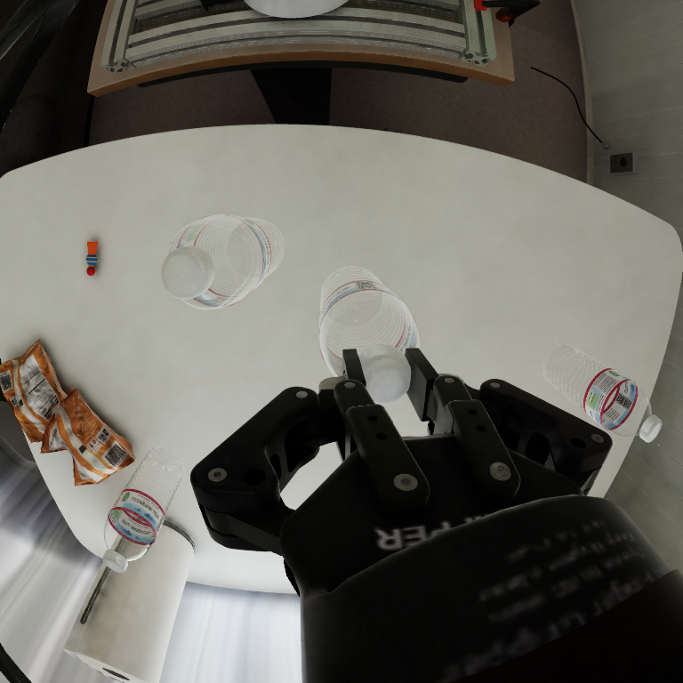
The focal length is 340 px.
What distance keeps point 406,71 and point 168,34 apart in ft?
1.072

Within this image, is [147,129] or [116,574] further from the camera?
[147,129]

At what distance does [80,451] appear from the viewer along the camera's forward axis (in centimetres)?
35.1

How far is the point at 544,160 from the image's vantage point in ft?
3.236

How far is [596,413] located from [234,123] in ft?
3.902

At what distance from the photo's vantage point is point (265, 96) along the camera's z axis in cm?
49.8

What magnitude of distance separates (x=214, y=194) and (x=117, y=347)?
0.752ft

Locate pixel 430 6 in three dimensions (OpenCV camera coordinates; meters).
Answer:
(0.116, -0.434, 0.267)

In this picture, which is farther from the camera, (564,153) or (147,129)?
(564,153)

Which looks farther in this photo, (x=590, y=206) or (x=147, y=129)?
(x=147, y=129)

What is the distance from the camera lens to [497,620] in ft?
0.084

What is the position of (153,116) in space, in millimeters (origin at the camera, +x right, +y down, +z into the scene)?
(-658, -785, 858)

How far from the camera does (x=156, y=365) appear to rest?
376 millimetres

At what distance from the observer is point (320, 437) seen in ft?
0.389

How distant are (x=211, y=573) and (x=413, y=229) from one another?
69.8 centimetres

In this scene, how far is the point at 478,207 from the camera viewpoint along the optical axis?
0.340 metres

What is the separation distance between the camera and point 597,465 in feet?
0.271
